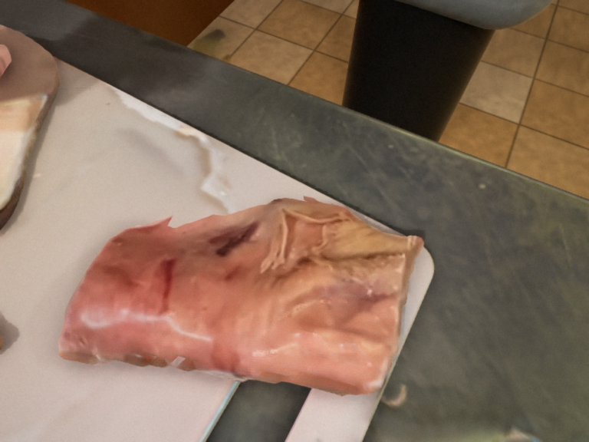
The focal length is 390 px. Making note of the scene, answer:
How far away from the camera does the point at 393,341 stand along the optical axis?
172 mm

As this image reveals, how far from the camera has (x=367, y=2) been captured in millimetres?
343

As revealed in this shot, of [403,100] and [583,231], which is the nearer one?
[583,231]

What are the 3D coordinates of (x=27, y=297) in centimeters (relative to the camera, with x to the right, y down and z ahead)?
(-13.4, 3.8, 19.5)

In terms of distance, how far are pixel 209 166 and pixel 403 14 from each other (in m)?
0.211

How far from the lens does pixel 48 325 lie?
18.9 cm

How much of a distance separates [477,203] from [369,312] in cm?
11.5

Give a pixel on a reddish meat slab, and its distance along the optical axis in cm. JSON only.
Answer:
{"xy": [312, 295], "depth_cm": 18.0}

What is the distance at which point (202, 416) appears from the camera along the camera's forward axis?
171 mm

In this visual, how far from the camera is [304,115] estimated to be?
27.5cm

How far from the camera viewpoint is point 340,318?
0.177m

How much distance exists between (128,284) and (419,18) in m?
0.294

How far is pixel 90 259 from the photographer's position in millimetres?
206

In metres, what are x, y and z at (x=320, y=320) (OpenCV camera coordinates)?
(0.012, 0.044, 0.174)

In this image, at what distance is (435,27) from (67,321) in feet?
1.073

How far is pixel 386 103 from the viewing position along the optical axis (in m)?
0.396

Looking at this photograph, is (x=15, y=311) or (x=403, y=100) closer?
(x=15, y=311)

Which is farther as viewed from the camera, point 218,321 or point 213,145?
point 213,145
